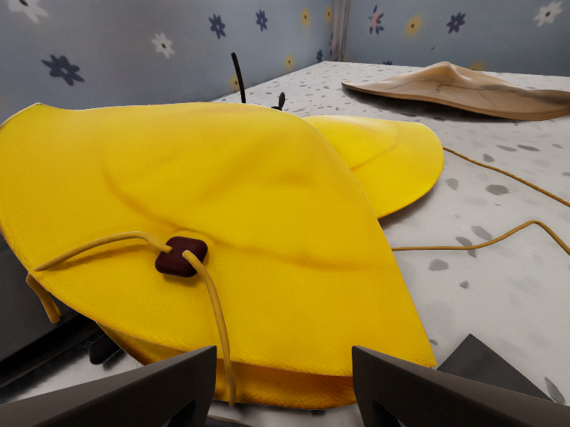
Q: Compared with the yellow bucket hat @ (415,159), is the brown bucket hat @ (451,90) farther from the camera? Return a boolean.
A: True
Q: Compared with the spot at (194,207), is the spot at (215,73) farther from the camera? Return a boolean.
A: True
Q: Compared with the spot at (232,277), is the spot at (249,32) farther from the camera? Return a boolean.
A: True
Q: Compared with the spot at (19,362), is the spot at (564,181) farther from the camera? Return a boolean.
A: True
Q: If I drew a straight line from the spot at (510,70) to the spot at (232,277), how long would it be in inches? Leave out the unit.
A: 32.2
Q: What distance is the spot at (510,70) from the camera at in inches? Leave out the unit.
A: 18.5
